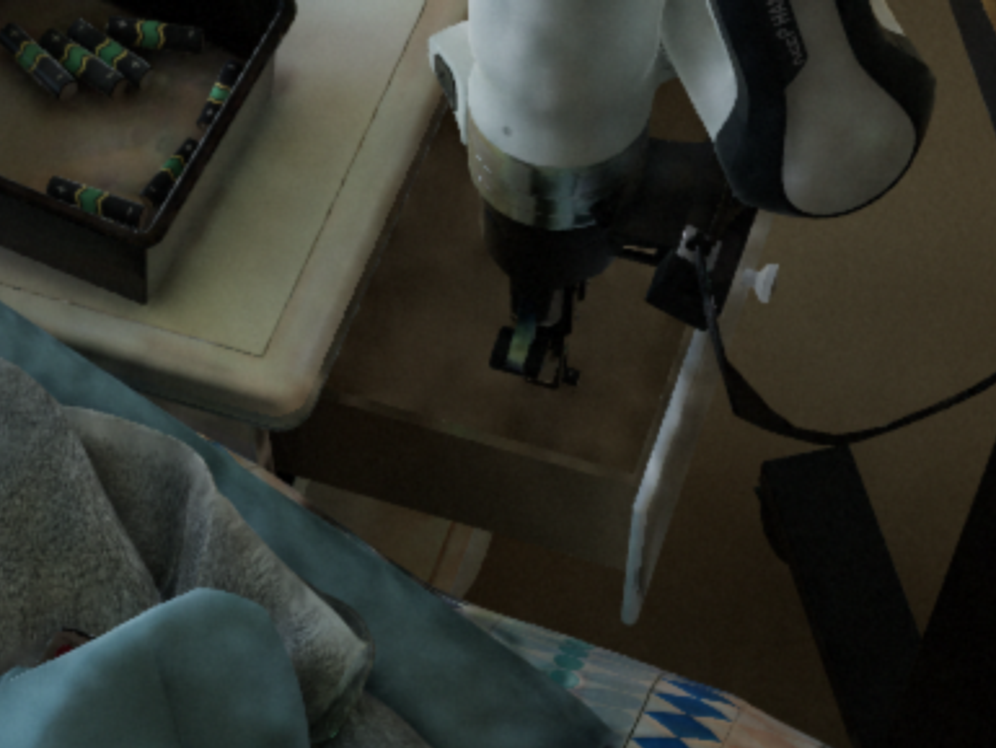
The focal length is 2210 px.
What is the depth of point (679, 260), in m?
1.06
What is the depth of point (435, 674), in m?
0.99
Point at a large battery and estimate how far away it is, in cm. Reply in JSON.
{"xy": [89, 63], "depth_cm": 110.5}
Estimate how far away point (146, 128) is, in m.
1.11
